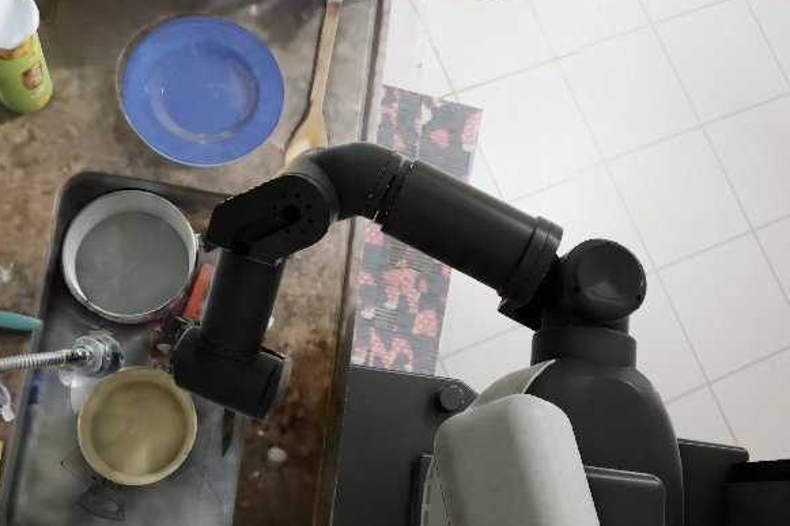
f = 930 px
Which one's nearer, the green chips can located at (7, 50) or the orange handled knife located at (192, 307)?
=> green chips can
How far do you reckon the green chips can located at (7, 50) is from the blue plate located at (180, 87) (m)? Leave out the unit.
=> 0.28
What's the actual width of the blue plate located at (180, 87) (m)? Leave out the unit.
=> 0.23
